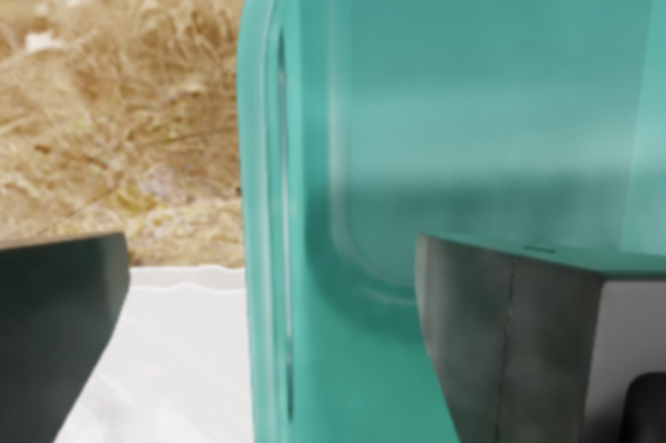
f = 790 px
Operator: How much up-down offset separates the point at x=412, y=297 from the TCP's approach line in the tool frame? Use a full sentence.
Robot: Looking through the wrist camera, the vertical separation between the gripper's forward line and the point at x=412, y=297 is 0.070 m down.
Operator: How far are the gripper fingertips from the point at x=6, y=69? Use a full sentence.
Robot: Right now, the point at x=6, y=69 is 0.193 m from the gripper tips.
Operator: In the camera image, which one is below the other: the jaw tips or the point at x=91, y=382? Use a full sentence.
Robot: In the camera image, the point at x=91, y=382 is below the jaw tips.
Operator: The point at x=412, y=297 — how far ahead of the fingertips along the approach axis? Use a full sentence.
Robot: The remaining forward travel before the fingers are even with the point at x=412, y=297 is 0.117 m.
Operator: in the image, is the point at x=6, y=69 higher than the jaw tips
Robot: Yes.
